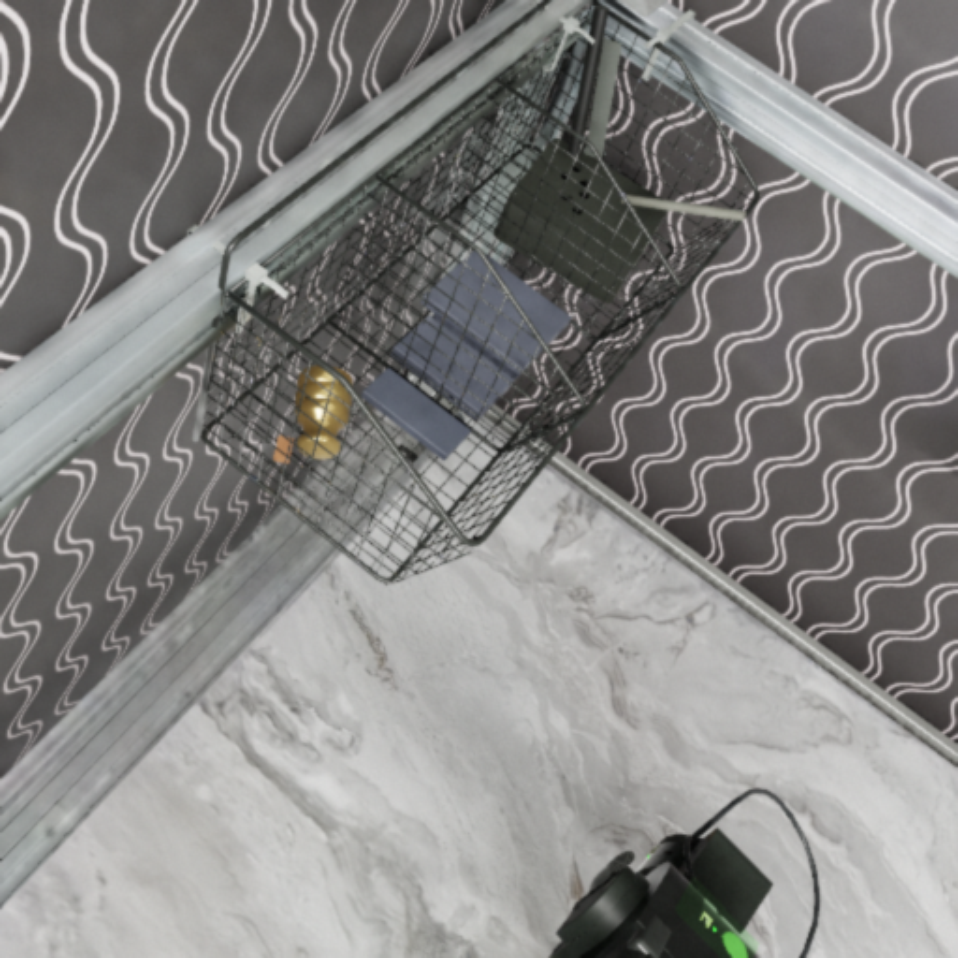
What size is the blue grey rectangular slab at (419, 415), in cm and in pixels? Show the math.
Actual size ≈ 5.7 cm
Edges: (374, 381), (458, 445)
Size in pixels = √((458 − 374)² + (445 − 381)²) = 106 px
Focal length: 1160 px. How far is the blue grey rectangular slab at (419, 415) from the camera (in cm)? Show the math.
Distance = focal length × actual size / size in pixels = 1160 × 5.7 / 106 = 62.4 cm
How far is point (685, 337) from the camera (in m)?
0.88
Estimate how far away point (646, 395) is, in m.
0.94
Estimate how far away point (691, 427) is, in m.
0.93
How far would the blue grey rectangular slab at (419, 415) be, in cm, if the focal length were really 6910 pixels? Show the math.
Distance = focal length × actual size / size in pixels = 6910 × 5.7 / 106 = 371.6 cm
